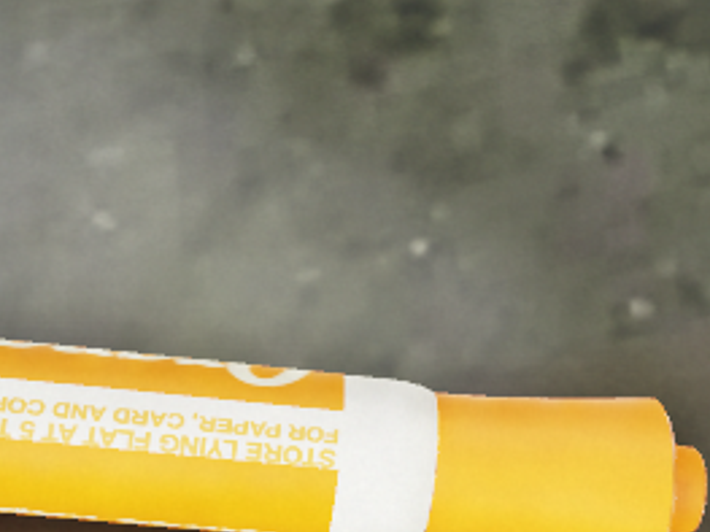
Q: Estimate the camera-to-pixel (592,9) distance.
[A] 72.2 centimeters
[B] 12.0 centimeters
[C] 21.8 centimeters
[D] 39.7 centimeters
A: [C] 21.8 centimeters
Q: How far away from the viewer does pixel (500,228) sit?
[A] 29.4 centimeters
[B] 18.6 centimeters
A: [B] 18.6 centimeters
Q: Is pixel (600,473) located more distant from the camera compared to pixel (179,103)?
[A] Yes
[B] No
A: [B] No
